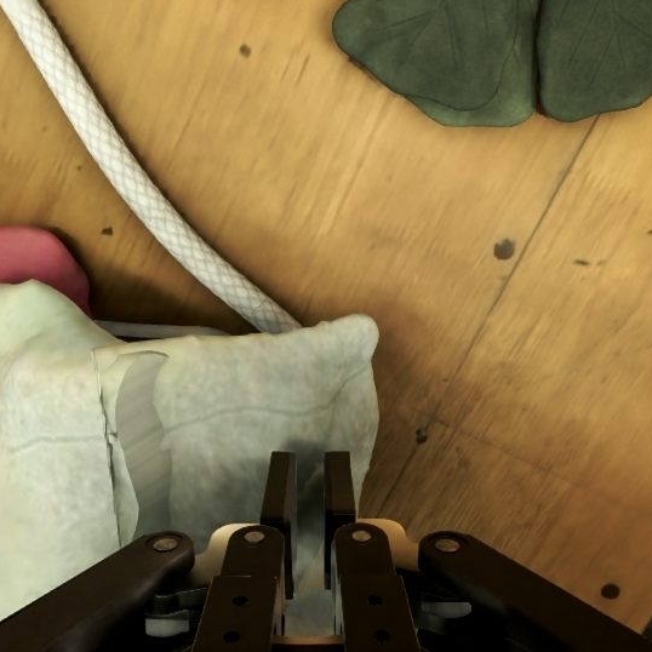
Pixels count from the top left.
### The thick white rope at (27, 12) and the point at (11, 341): which is further from the camera?
thick white rope at (27, 12)

### Please report the distance between the lens and the vegetable plushie at (434, 22). In centimeters, please.
24.4

### Next: the point at (67, 118) or the point at (221, 432), which is closer to the camera?
point at (221, 432)

### How far is the point at (141, 573) from where the picture was taken, in centimeters?
13.7

### What's the 3D distance the thick white rope at (27, 12) to the vegetable plushie at (434, 22), in centimeters?
15.0

### Please tell me the depth of the point at (113, 608) as seen from the camera. In centimeters, please.
13.0

### depth of the point at (201, 527)
In centimeters, please.
20.1

### camera to the point at (239, 307) distance pls
In centimeters, please.
28.9

